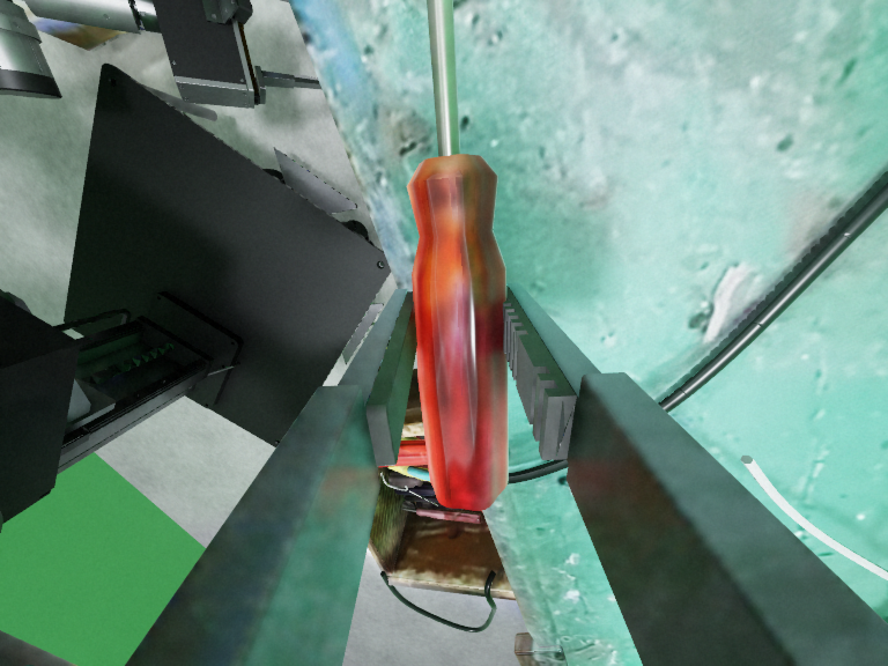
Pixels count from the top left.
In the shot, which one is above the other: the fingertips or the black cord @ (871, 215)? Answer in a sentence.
In the shot, the black cord @ (871, 215) is above the fingertips.
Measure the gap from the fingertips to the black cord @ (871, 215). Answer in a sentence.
The black cord @ (871, 215) is located 0.143 m from the end effector's fingertips.
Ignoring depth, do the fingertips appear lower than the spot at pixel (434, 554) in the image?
No.
